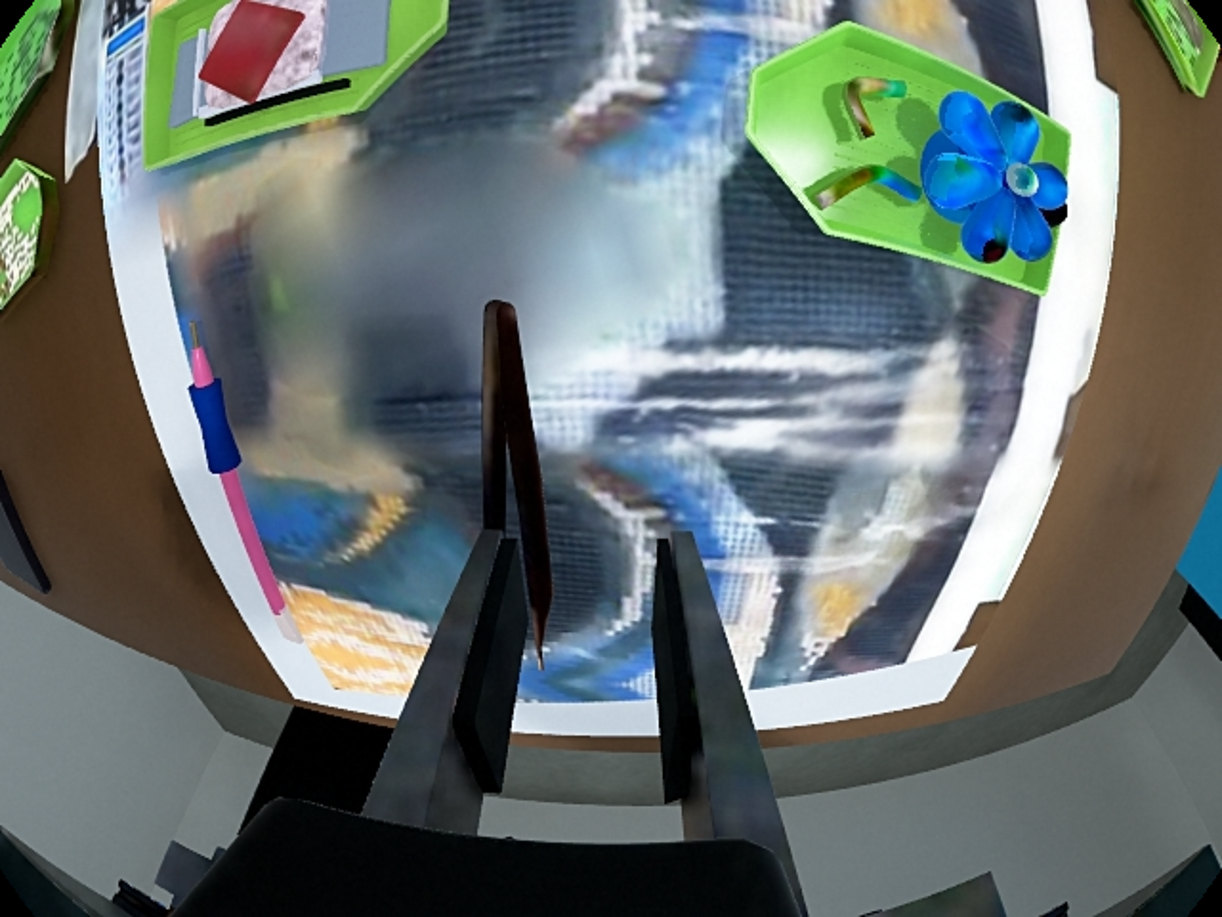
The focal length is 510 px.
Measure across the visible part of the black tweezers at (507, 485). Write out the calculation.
Actual size ≈ 1.5 cm
Opposite edges: (483, 488), (541, 482)
Size in the image = √((541 − 483)² + (488 − 482)²) = 58 px
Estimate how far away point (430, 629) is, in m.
0.162
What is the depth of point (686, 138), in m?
0.093
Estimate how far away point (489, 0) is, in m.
0.076
